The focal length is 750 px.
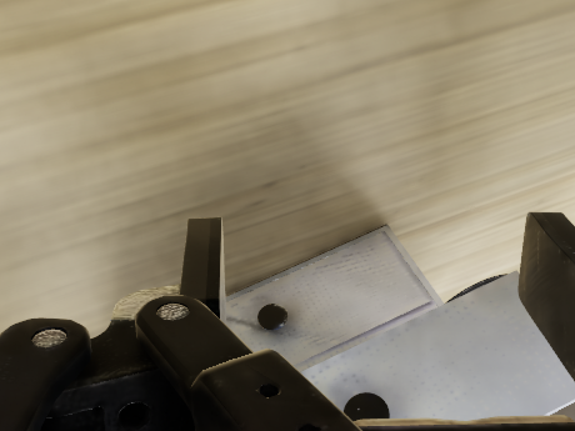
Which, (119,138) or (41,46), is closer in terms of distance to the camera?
(41,46)

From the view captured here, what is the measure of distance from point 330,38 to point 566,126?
0.191 m

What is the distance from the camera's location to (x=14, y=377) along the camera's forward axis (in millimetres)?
102

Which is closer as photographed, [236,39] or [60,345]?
[60,345]

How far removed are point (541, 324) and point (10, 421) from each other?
0.355 feet

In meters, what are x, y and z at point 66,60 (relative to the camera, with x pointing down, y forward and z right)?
(-0.055, 0.262, -0.079)

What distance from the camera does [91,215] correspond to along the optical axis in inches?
12.68

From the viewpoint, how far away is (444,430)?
0.097 metres

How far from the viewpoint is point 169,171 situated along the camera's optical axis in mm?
323

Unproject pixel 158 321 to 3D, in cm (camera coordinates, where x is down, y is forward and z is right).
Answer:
(1.6, 11.5, -2.0)

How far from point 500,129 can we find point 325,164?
0.353 feet

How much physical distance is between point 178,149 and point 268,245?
96 mm

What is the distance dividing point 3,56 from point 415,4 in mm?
168

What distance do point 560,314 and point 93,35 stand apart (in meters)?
0.185

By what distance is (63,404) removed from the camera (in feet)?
0.359

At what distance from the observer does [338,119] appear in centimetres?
34.6

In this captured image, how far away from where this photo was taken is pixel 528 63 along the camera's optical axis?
377 mm

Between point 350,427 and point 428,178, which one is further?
point 428,178

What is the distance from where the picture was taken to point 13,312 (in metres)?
0.345

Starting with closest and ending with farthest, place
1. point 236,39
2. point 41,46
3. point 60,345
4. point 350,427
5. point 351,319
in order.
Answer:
point 350,427 < point 60,345 < point 41,46 < point 236,39 < point 351,319

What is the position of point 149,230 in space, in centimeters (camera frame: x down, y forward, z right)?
(0.7, 34.5, -6.4)

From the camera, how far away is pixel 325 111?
339 millimetres

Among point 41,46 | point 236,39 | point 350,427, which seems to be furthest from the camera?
point 236,39
